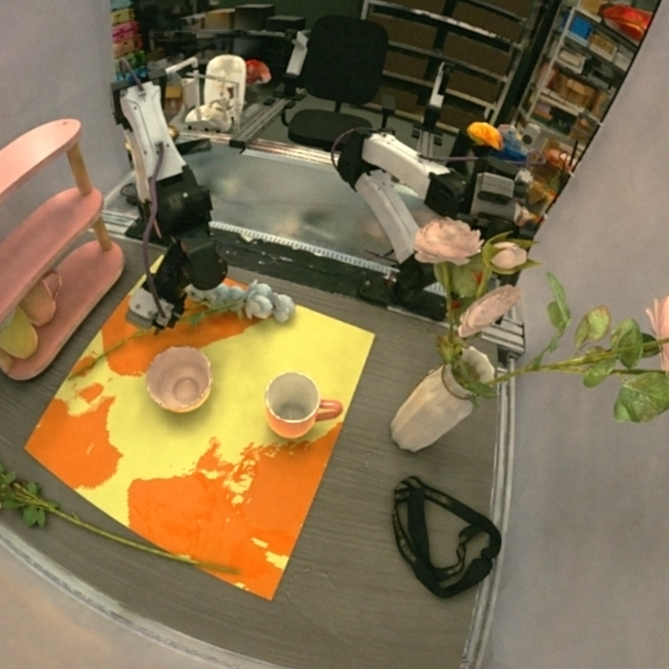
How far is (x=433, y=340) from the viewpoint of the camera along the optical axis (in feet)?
2.432

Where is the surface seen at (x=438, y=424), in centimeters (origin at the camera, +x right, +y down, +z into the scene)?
(14.9, 12.8, 48.6)

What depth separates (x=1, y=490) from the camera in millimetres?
401

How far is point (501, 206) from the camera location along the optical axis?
405 mm

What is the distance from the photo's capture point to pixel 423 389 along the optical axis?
18.86 inches

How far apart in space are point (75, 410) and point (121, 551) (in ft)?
0.888

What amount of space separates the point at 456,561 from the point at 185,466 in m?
0.481

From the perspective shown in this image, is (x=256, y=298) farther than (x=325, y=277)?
No

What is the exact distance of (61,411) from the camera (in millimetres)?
530

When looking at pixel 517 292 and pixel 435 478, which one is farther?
pixel 435 478

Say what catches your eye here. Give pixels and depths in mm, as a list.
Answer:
- mug [289,410]: 606 mm
- white vase [431,405]: 463 mm
- pink tiered rack [47,228]: 520 mm
- bowl [179,388]: 597 mm
- pale pink rose stem [475,315]: 299 mm
- blue flower stem [212,297]: 670 mm

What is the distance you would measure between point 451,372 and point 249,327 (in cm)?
41.1

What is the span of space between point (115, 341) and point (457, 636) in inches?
32.87

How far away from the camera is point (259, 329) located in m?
0.694

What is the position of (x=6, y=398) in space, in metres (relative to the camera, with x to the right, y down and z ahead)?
(-0.677, 0.131, 0.515)

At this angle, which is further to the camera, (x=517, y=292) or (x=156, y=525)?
(x=156, y=525)

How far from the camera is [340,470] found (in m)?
0.568

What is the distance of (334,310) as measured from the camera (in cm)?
74.7
